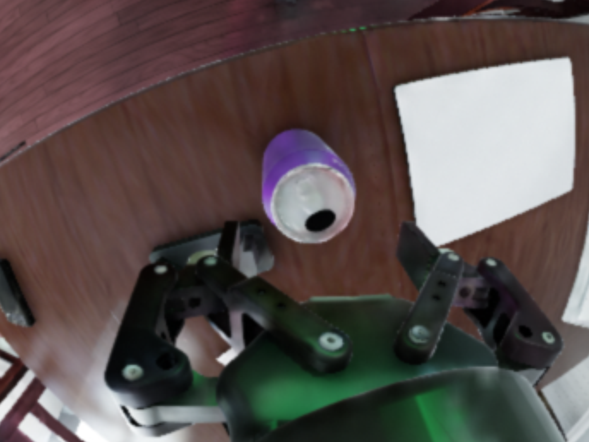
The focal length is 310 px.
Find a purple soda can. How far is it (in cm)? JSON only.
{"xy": [310, 182], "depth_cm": 19.3}
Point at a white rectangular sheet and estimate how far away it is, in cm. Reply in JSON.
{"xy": [468, 143], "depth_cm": 29.2}
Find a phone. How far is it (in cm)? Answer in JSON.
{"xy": [7, 298], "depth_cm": 37.3}
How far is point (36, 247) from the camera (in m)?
0.352
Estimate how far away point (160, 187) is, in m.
0.320
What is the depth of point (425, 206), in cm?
32.3
